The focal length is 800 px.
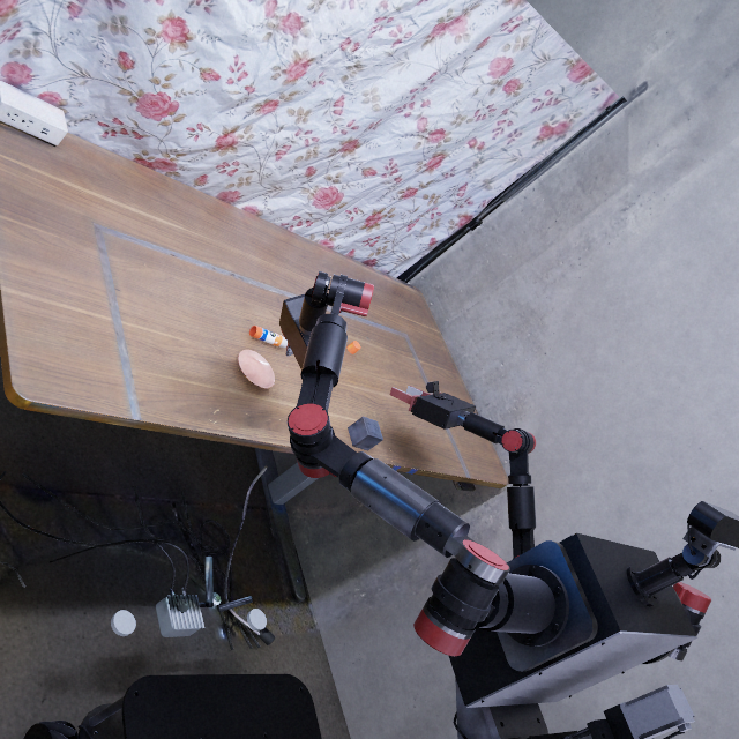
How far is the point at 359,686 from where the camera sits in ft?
8.280

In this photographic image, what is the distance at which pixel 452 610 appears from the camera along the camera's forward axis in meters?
1.039

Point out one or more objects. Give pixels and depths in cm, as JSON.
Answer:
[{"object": "white power strip", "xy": [53, 122], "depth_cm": 162.3}, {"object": "pink disc", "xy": [253, 365], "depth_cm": 172.5}, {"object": "dark gray block", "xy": [361, 428], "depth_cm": 182.5}]

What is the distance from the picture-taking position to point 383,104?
76.61 inches

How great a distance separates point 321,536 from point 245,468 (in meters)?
0.380

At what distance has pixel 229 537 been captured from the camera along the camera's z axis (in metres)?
2.611

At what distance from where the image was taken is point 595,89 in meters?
2.211

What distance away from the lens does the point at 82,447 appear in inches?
94.70

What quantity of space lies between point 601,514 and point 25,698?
1488 mm

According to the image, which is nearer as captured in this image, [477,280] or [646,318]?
[646,318]

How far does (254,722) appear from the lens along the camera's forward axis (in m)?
1.886

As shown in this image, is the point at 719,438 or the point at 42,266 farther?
the point at 719,438

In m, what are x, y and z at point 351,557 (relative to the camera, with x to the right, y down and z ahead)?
(-0.059, 0.621, 2.655)

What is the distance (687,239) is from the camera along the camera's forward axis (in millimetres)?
2139

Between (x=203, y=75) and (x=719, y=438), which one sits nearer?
(x=203, y=75)

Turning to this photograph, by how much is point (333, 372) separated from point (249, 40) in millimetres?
815

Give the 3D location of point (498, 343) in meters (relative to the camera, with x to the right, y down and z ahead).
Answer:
(0.395, -0.080, 2.458)

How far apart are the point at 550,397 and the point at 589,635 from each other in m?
1.220
